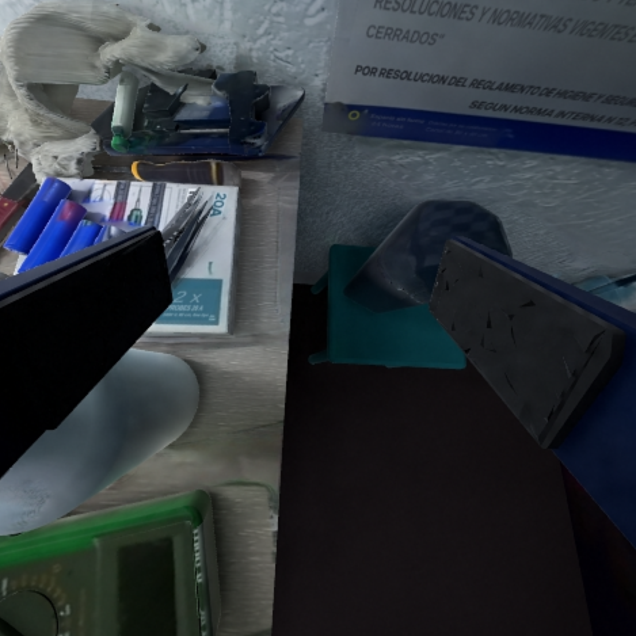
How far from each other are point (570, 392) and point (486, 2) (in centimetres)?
31.5

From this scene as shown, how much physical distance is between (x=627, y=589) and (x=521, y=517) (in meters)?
0.228

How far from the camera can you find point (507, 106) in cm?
28.5

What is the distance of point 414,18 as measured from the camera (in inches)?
7.79

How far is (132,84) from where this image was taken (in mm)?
202

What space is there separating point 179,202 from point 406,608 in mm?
1212

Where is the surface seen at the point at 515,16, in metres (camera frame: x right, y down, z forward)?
(0.161, -0.254, 0.201)

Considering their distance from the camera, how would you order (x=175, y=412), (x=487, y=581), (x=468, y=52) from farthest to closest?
(x=487, y=581) > (x=468, y=52) > (x=175, y=412)

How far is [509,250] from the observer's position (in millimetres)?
394

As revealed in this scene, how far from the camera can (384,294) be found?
1.455ft

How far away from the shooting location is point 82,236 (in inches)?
7.40

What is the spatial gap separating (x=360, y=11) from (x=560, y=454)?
0.311 meters

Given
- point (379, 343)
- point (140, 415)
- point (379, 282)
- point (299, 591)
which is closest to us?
point (140, 415)

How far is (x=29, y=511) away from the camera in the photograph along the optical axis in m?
0.099

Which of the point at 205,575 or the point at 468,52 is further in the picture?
the point at 468,52

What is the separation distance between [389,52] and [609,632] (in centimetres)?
149.8

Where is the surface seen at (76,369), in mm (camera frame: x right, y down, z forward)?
(-48, 8, 52)

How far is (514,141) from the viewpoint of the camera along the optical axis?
336 millimetres

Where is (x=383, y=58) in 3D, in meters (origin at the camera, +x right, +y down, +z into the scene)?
(0.060, -0.253, 0.228)

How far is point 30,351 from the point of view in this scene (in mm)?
42

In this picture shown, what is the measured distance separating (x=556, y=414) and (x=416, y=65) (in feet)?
1.074

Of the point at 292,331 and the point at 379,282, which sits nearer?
the point at 379,282

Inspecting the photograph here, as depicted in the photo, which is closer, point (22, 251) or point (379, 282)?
point (22, 251)
